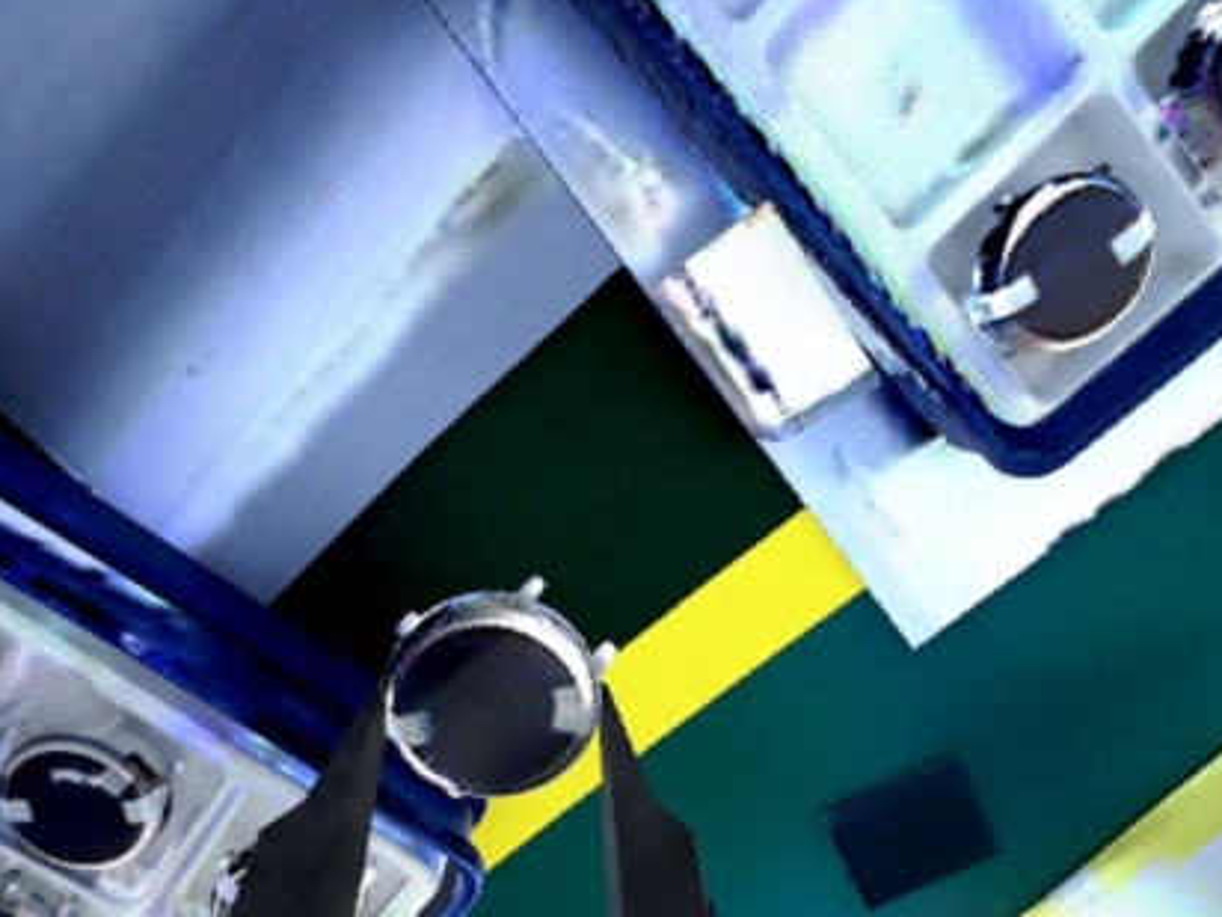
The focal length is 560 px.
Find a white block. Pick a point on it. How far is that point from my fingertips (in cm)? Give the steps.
Where the fingertips would meet: pixel (492, 680), depth ≈ 12.2 cm
White block: pixel (775, 354), depth ≈ 15.7 cm
Ahead = object depth - fingertip depth = 15.7 - 12.2 = 3.5 cm
Right of the fingertips ≈ 7.5 cm
Down from the fingertips ≈ -8.1 cm
Total distance = sqrt(ahead^2 + right^2 + down^2) = sqrt(3.5^2 + 7.5^2 + (-8.1)^2) = 11.6 cm
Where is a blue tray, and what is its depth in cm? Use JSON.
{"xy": [292, 719], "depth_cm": 16.2}
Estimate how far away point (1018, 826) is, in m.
0.23
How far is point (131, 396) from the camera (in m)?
0.18
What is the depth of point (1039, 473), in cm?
16.1
